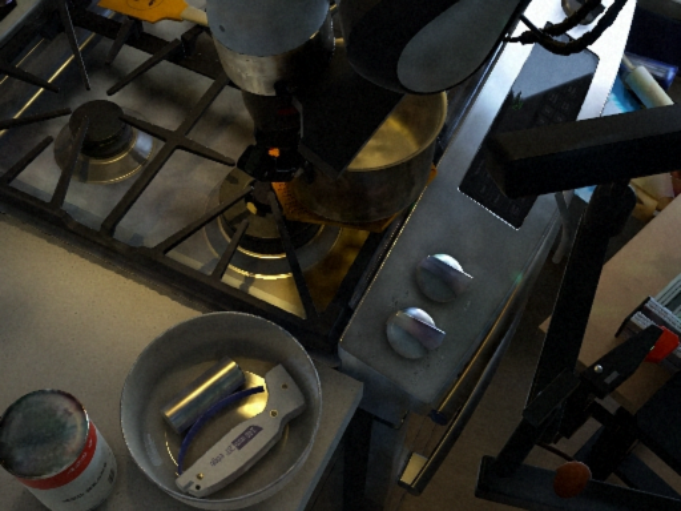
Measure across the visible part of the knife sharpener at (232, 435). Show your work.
True span ≈ 13.9 cm
Edges: (175, 481), (296, 384)
Span in pixels = √((296 - 175)² + (481 - 384)²) = 155 px
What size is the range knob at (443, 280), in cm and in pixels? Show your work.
True span ≈ 5.2 cm
Edges: (423, 258), (457, 295)
Span in pixels = √((457 - 423)² + (295 - 258)²) = 50 px
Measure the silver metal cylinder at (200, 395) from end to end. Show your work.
True span ≈ 8.2 cm
Edges: (167, 422), (238, 366)
Span in pixels = √((238 - 167)² + (422 - 366)²) = 90 px
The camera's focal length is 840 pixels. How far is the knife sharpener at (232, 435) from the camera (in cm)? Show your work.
Distance = focal length × true span / span in pixels = 840 × 13.9 / 155 = 75.3 cm
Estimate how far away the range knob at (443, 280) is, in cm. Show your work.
Distance = focal length × true span / span in pixels = 840 × 5.2 / 50 = 87.4 cm
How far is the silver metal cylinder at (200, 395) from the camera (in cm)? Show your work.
Distance = focal length × true span / span in pixels = 840 × 8.2 / 90 = 76.5 cm
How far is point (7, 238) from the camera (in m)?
0.91
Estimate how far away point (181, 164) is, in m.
1.00
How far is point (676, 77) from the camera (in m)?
2.11
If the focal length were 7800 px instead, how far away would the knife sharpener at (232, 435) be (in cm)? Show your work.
Distance = focal length × true span / span in pixels = 7800 × 13.9 / 155 = 699.5 cm
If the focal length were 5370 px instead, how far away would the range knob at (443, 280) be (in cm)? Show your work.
Distance = focal length × true span / span in pixels = 5370 × 5.2 / 50 = 558.5 cm
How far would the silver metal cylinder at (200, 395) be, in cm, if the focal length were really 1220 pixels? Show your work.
Distance = focal length × true span / span in pixels = 1220 × 8.2 / 90 = 111.2 cm
